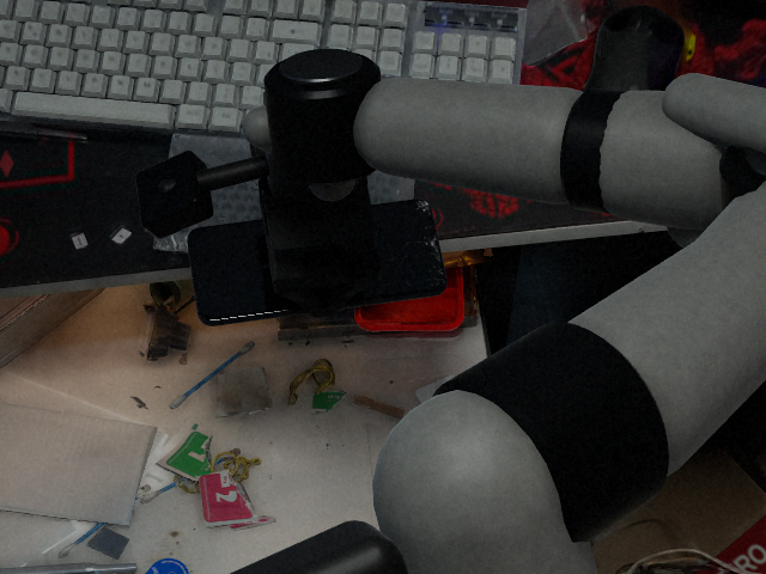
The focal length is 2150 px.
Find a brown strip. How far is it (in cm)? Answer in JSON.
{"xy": [397, 414], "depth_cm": 158.4}
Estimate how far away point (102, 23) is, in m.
1.567
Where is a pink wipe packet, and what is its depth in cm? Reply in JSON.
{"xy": [222, 496], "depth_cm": 153.9}
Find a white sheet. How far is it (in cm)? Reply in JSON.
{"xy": [89, 468], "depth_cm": 155.5}
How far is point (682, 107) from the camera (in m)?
1.064
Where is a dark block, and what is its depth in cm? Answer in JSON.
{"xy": [176, 335], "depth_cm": 161.3}
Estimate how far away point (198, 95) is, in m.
1.540
